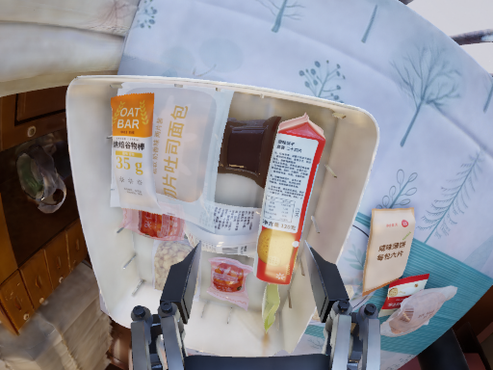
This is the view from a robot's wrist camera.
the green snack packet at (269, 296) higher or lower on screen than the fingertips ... lower
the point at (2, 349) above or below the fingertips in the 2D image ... below
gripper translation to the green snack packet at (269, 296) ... right: 2cm; down: 14cm; forward: 7cm
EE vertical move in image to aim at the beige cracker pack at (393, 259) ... down
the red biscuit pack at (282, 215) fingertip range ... 5cm
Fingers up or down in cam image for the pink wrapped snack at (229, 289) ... down
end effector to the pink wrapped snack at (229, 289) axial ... 8cm
